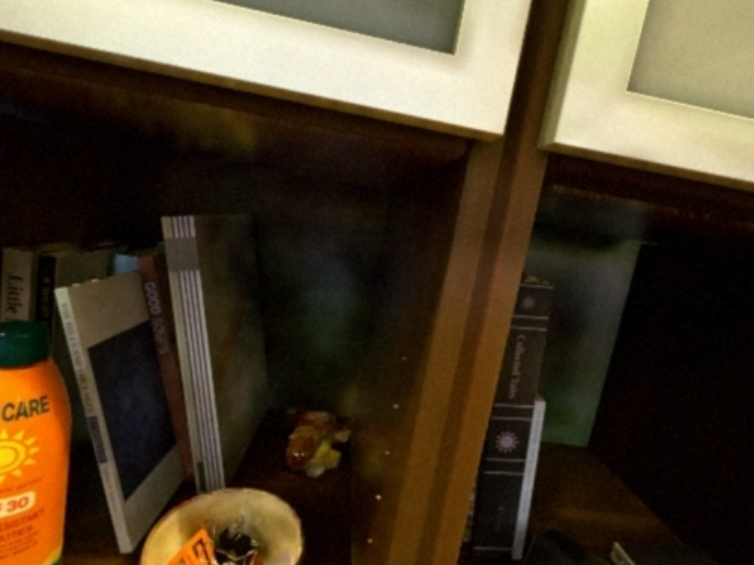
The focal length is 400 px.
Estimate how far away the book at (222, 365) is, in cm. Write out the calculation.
True span ~ 26.7 cm
Edges: (206, 215), (235, 473)
Apparent span = sqrt((235 - 206)**2 + (473 - 215)**2) = 260 px
Distance from the camera = focal length * true span / apparent span = 400 * 26.7 / 260 = 41.1 cm
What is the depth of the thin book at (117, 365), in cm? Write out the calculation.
True span ~ 21.5 cm
Edges: (96, 279), (156, 518)
Apparent span = sqrt((156 - 96)**2 + (518 - 279)**2) = 246 px
Distance from the camera = focal length * true span / apparent span = 400 * 21.5 / 246 = 35.0 cm
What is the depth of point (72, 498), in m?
0.367
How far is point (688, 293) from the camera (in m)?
0.498
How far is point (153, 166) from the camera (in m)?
0.524
